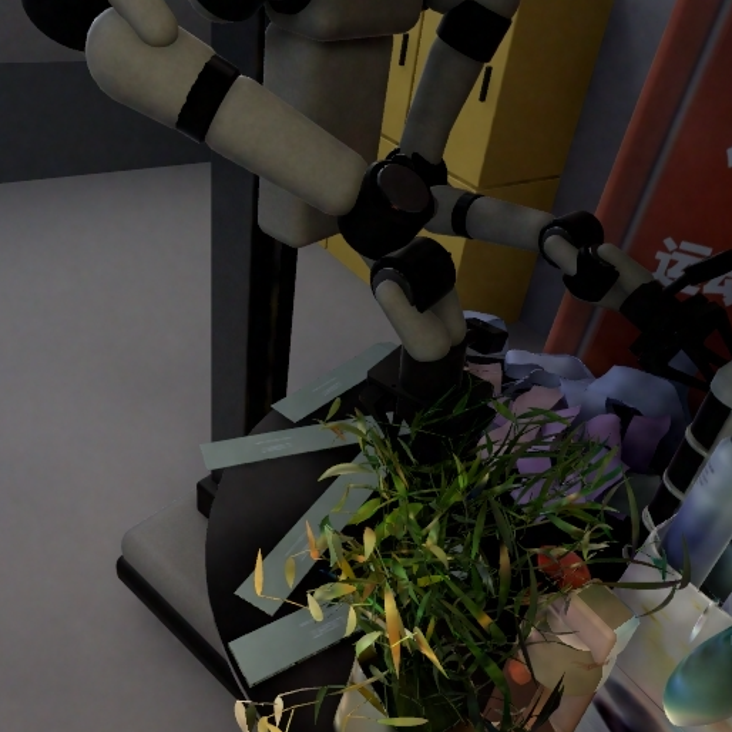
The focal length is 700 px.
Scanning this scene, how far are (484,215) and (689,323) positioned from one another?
0.983 feet

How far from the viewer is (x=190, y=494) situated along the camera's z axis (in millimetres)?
1543

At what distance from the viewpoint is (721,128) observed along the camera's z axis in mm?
953

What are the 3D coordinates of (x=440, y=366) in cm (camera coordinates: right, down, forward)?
(6.3, 0.1, 59.1)

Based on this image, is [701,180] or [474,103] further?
[474,103]

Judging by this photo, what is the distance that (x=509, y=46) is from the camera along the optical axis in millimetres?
1950

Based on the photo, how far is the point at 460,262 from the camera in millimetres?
2344

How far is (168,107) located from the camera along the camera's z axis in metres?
0.506

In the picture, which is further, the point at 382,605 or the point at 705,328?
the point at 705,328

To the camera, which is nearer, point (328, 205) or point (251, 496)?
point (328, 205)

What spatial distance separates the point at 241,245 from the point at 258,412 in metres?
0.334

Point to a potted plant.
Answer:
(410, 702)

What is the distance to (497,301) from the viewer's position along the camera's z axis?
2588 mm

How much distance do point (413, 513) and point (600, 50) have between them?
83.01 inches

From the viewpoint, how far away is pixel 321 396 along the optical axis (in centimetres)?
104.9

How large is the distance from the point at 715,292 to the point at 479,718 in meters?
0.802

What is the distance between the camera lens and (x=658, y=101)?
39.98 inches

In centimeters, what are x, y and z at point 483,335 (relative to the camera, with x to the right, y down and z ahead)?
(11.2, -2.9, 66.7)
